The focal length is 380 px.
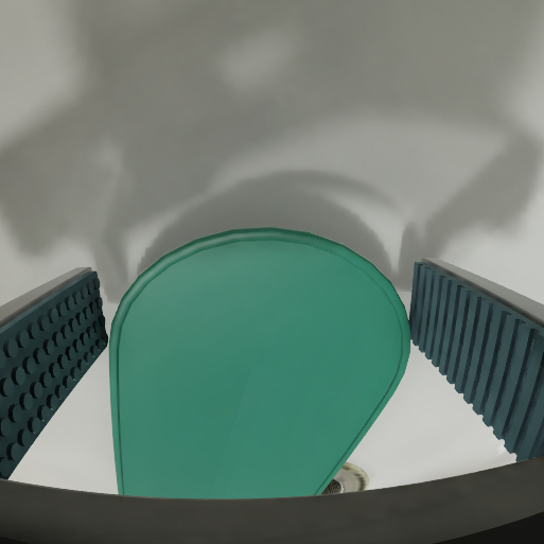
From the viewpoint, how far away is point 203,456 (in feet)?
0.411

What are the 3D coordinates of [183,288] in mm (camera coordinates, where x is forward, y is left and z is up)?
(90, 21, -4)

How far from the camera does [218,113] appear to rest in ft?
0.281

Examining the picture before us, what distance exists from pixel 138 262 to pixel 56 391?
51 mm

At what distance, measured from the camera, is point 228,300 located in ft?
0.304

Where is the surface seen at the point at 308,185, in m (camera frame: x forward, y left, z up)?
(0.101, -0.010, 0.024)

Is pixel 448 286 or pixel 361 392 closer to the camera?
pixel 448 286

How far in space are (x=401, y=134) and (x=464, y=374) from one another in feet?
0.204

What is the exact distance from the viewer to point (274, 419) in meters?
0.116

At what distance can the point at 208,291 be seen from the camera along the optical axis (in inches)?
3.59

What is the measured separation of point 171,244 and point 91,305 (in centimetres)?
3.0

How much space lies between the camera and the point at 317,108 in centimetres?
8.8

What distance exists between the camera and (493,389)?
0.059m

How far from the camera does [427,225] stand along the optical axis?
110mm

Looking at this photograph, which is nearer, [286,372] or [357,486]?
[286,372]

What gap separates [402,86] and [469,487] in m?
0.090

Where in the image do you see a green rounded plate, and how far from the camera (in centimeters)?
(275, 390), 10.9 centimeters

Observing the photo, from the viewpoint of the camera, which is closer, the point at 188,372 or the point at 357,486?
the point at 188,372
